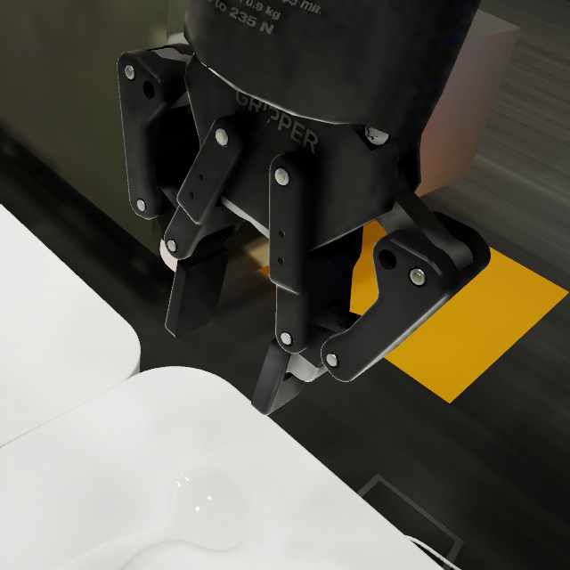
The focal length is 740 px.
Let me know the depth of the clear spoon at (214, 501). In metres, please.
0.435 metres

How far does the camera sit from the spot at pixel (134, 346), in metres?
0.536 metres

What is the distance between the camera and the spot at pixel (304, 30), in metres?
0.170 metres

What is the depth separation between the spot at pixel (320, 24) and the spot at pixel (396, 321), the farther of the two, in metres?
0.040 metres

I need the actual distance from the clear spoon at (214, 501) to the spot at pixel (320, 24), not the on-screen one. In metres, please.
0.330 metres

Not the pixel distance, the real one: how far is the spot at pixel (314, 26) from the spot at pixel (304, 30), in metres?
0.003 metres

